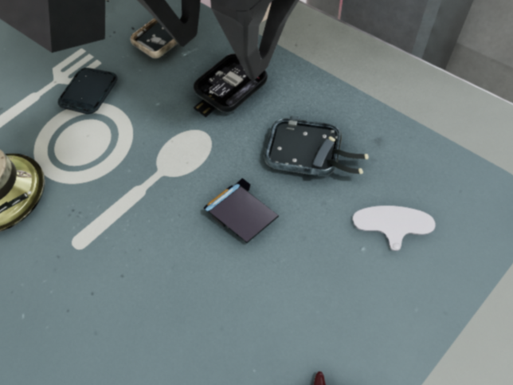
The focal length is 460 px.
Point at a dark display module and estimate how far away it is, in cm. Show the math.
Location: (239, 213)
Endpoints: (223, 191), (259, 232)
Size in the image = √((259 - 223)² + (232 - 191)²) = 55 px
Physical size ≈ 3.3 cm
Distance from the camera = focal length · physical size / size in the image = 460 · 3.3 / 55 = 27.6 cm
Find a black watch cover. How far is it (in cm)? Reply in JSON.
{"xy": [81, 86], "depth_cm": 33.7}
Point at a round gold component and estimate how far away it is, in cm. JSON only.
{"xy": [17, 192], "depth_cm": 28.3}
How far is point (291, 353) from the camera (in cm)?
22.6
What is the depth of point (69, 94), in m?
0.334
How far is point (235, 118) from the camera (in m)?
0.307
